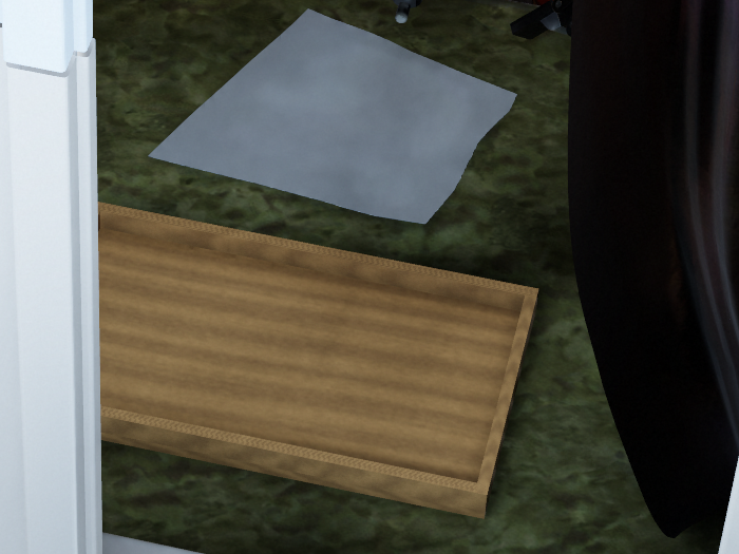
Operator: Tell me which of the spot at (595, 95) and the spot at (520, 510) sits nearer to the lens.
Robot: spot at (595, 95)
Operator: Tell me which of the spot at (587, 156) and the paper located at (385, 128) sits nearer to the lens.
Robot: spot at (587, 156)
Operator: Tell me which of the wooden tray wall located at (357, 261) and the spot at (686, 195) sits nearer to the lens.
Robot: spot at (686, 195)
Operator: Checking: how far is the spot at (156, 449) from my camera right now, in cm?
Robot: 221
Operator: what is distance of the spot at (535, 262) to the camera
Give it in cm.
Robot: 234
